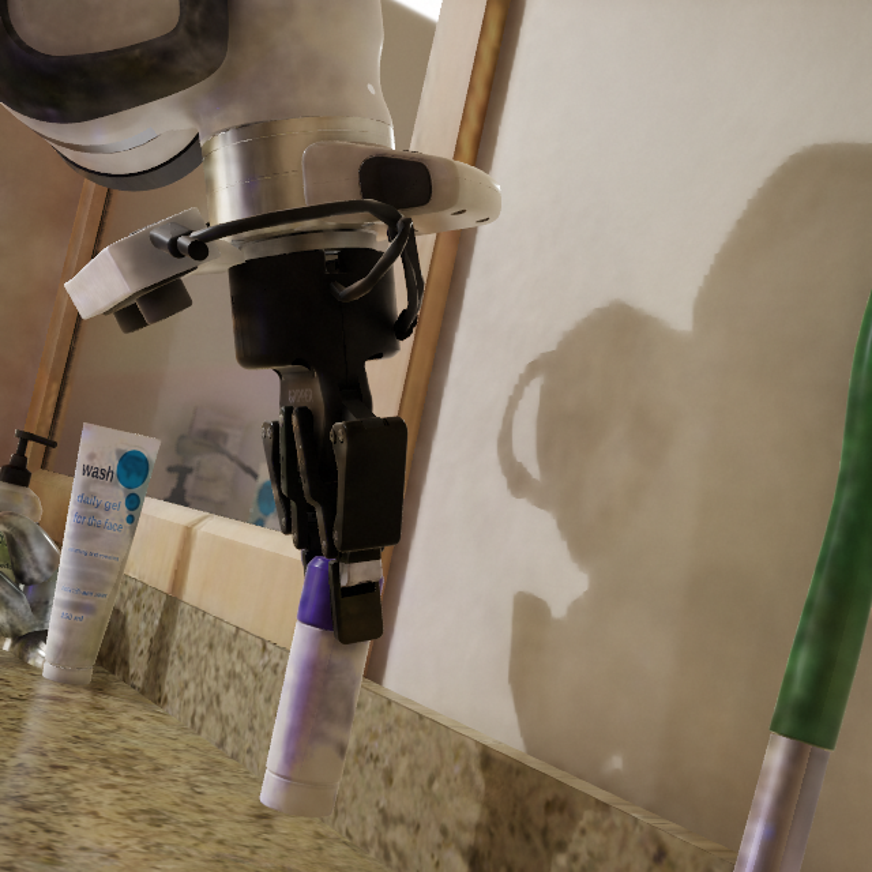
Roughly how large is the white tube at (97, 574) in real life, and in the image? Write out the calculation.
True size ≈ 18.2 cm
Edge pixels: (81, 668), (122, 430)
Size in the image = √((122 - 81)² + (668 - 430)²) = 242 px
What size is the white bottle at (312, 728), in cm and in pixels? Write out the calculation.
True size ≈ 8.3 cm
Edge pixels: (294, 816), (333, 631)
Size in the image = √((333 - 294)² + (816 - 631)²) = 189 px
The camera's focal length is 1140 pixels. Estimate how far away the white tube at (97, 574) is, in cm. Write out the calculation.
Distance = focal length × true size / size in the image = 1140 × 18.2 / 242 = 85.7 cm
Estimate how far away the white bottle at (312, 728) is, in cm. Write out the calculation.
Distance = focal length × true size / size in the image = 1140 × 8.3 / 189 = 50.1 cm
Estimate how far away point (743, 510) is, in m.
0.459
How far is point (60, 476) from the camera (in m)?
1.222
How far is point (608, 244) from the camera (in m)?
0.565
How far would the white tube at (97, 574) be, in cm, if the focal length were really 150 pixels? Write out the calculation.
Distance = focal length × true size / size in the image = 150 × 18.2 / 242 = 11.3 cm
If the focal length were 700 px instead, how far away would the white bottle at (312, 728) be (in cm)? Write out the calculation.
Distance = focal length × true size / size in the image = 700 × 8.3 / 189 = 30.7 cm
